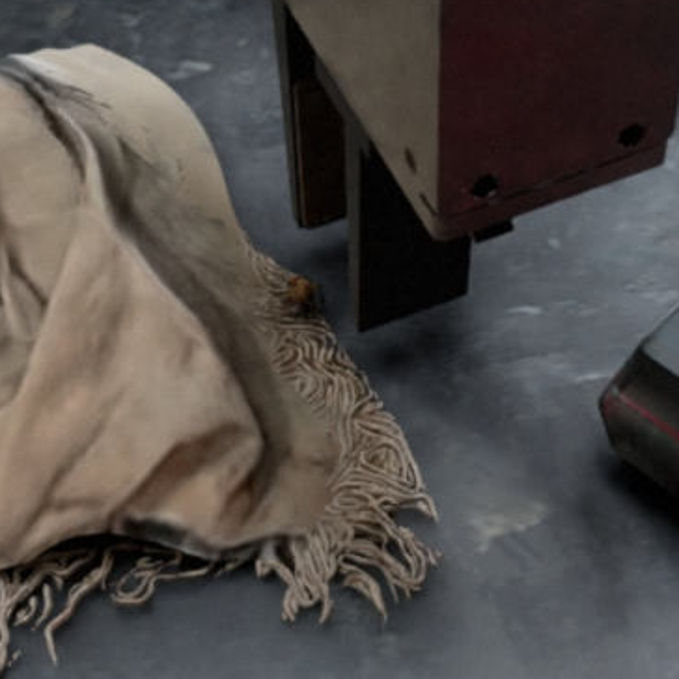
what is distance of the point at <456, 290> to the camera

43.0 cm

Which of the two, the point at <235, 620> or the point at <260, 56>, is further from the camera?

The point at <260, 56>

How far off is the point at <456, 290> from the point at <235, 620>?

8.8 cm

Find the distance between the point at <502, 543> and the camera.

40.5 cm

